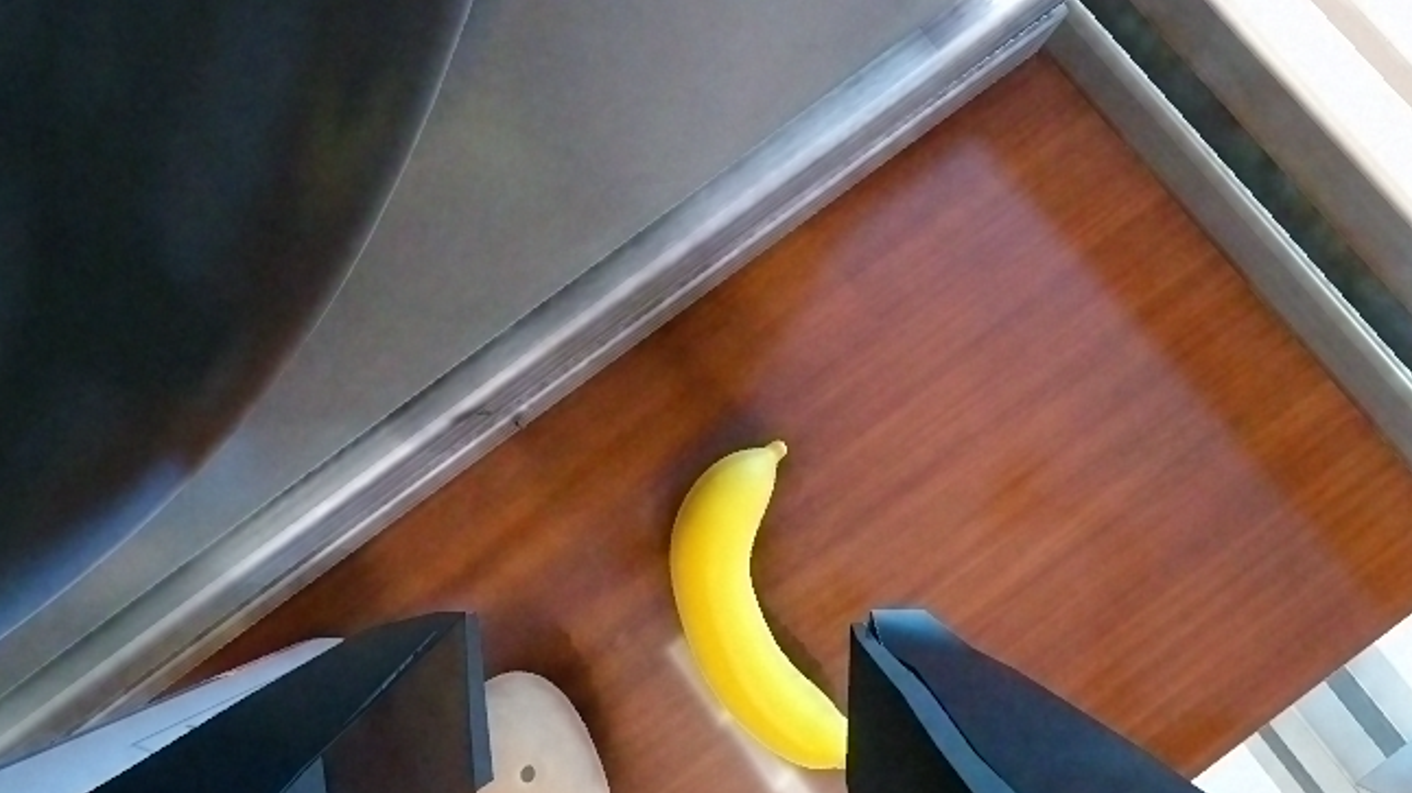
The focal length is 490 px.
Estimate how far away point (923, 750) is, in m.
0.044
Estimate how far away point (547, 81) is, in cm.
6.4
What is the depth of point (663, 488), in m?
0.151
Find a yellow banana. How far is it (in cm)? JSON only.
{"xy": [726, 525], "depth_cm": 12.2}
